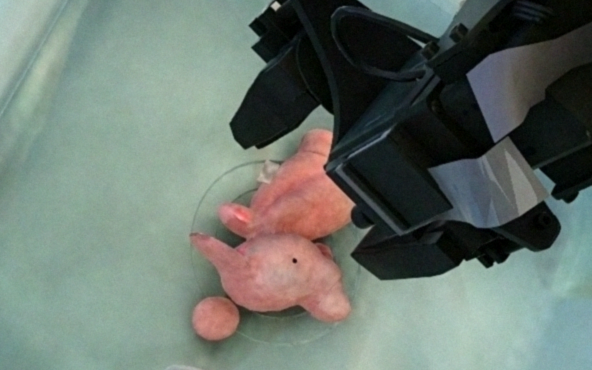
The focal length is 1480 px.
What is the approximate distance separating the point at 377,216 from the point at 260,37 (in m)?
0.07

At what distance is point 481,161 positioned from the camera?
0.32m

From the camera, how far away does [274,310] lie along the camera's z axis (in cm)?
44.8

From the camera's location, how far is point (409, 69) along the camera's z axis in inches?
15.32

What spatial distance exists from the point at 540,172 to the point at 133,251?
0.15 m

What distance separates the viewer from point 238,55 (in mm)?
478

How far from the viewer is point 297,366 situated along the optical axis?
457 mm

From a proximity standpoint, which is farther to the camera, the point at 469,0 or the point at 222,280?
the point at 222,280

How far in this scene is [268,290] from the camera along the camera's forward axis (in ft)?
1.44

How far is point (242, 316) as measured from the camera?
456mm

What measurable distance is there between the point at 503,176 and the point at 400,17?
16.3 centimetres

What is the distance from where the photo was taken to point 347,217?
46.6 centimetres

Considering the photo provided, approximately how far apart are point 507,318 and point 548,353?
0.02 metres

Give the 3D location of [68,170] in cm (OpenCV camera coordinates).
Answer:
(-6.7, -0.4, 44.0)

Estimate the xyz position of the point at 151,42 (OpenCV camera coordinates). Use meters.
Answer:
(-0.045, -0.045, 0.465)

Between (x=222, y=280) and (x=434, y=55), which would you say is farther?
(x=222, y=280)

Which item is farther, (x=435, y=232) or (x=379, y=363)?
(x=379, y=363)

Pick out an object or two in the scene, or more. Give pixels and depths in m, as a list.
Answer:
- pink plush toy (261, 280): 0.437 m
